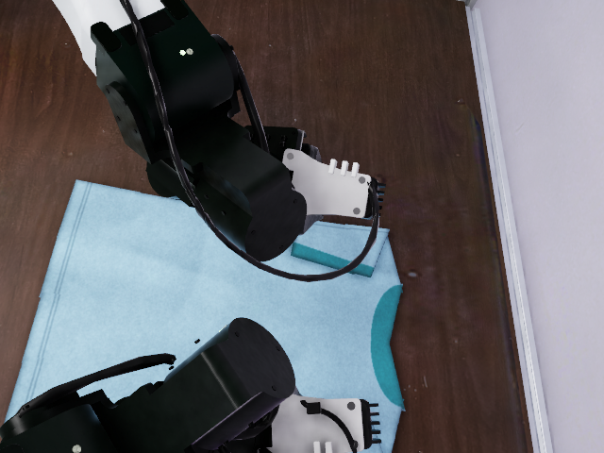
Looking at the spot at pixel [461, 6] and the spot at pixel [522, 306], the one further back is the spot at pixel [461, 6].
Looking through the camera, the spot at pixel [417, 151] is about 0.83 m away.
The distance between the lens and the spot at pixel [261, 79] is 0.82 m.
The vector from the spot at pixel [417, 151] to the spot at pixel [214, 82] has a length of 0.49 m.
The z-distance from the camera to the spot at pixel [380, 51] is 0.89 m.
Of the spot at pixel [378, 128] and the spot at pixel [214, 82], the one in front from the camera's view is the spot at pixel [214, 82].
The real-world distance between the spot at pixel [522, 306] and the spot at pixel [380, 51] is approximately 0.43 m.
